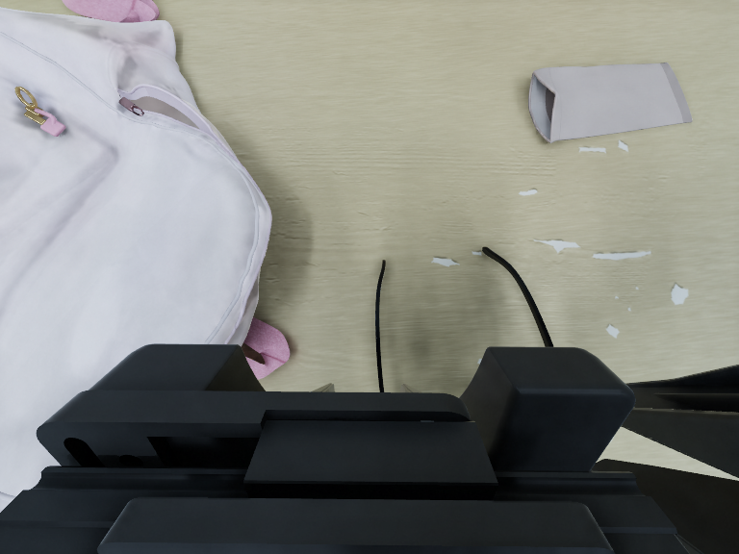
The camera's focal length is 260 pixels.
From this vantage point, how far off is the dark glasses at (505, 264)?
1: 11 cm
2: 25 cm
Answer: 2: 25 cm
From this vantage point, how far off is the pale pink pouch at (624, 92)?
1: 48 cm
2: 29 cm
Answer: 2: 29 cm
Measure the straight-line distance from the dark glasses at (505, 264) to the pale pink pouch at (624, 92).
1: 25 cm
2: 74 cm
3: 43 cm
4: 127 cm
Answer: 1: 25 cm
Which one's further back, the spot at (147, 286) or the spot at (224, 165)?
1: the spot at (147, 286)
2: the spot at (224, 165)
Answer: 2: the spot at (224, 165)
How far does the spot at (418, 344) lie from the point of view of this shot?
1: 26 cm
2: 10 cm
3: 16 cm
Answer: 1: 26 cm
Find the difference in distance from the camera, the spot at (456, 327) versus the spot at (277, 519).
1: 11 cm
2: 16 cm
3: 24 cm
Answer: 3: 24 cm
Who is nearer to the camera, the spot at (504, 302) or the spot at (126, 245)?
1: the spot at (126, 245)
2: the spot at (504, 302)
Answer: 1: the spot at (126, 245)
